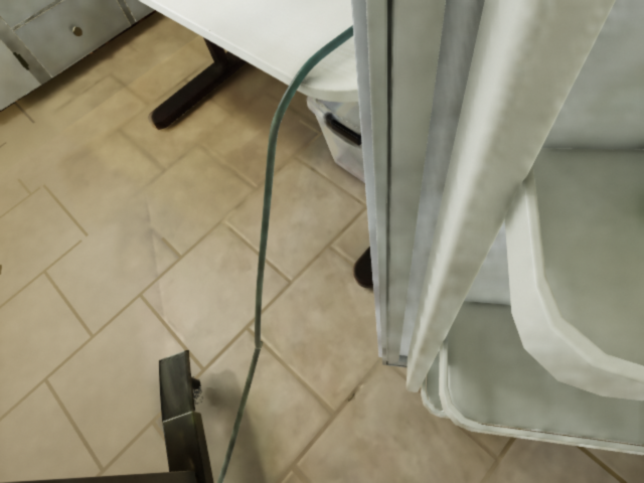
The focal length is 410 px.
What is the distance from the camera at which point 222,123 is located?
1401 millimetres

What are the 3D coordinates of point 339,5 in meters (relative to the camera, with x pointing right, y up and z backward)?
(0.019, 0.248, -0.431)

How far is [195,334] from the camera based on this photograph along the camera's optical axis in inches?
41.67

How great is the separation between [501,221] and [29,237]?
4.819 ft

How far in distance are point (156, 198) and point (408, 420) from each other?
0.963 meters

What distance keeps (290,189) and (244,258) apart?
0.252m

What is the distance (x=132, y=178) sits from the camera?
1.339 m

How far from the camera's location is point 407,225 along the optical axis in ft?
1.104

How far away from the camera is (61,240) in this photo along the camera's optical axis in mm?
1259

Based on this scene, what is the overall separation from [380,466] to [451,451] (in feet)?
0.496

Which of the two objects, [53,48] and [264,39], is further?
[53,48]

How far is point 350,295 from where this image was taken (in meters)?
1.051

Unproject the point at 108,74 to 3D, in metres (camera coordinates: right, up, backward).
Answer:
(-0.840, 0.654, -1.610)

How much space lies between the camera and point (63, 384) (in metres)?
1.043

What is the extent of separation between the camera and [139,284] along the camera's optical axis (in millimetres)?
1151

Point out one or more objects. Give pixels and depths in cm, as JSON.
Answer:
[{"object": "dark cable", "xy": [263, 243], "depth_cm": 48.2}]

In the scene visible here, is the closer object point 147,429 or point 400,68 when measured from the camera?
point 400,68

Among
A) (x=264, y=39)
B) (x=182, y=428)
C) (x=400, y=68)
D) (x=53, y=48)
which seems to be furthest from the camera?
(x=53, y=48)
